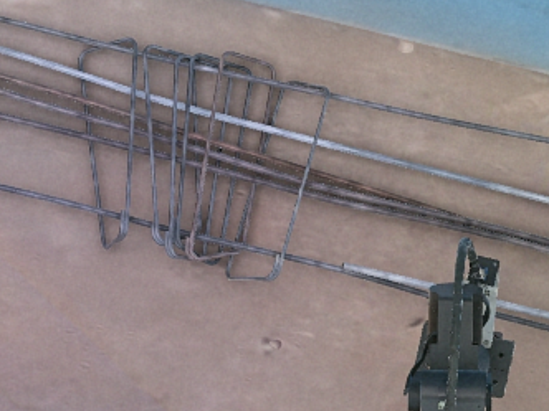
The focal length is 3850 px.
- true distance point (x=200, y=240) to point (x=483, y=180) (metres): 0.34
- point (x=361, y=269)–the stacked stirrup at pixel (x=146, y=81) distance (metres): 0.35
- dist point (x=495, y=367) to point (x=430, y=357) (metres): 0.14
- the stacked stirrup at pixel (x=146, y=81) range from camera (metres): 4.59
